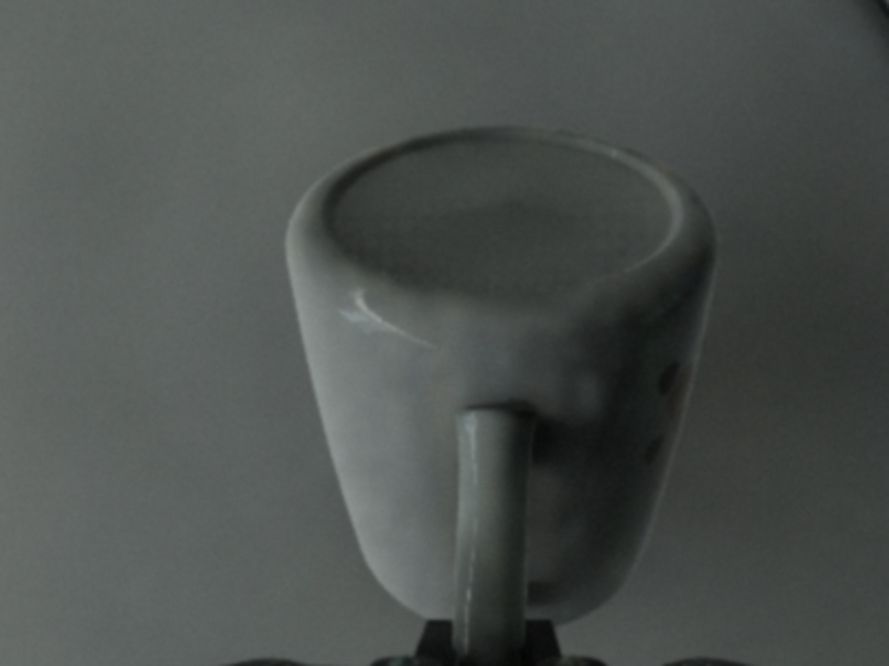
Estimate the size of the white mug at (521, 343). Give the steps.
Real size ≈ 13.0 cm
Endpoints: (478, 126), (577, 619)
Size in pixels = √((577 − 478)² + (619 − 126)²) = 503 px
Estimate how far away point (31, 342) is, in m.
0.271
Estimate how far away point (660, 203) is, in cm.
17.0
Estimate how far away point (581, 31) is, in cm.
27.0
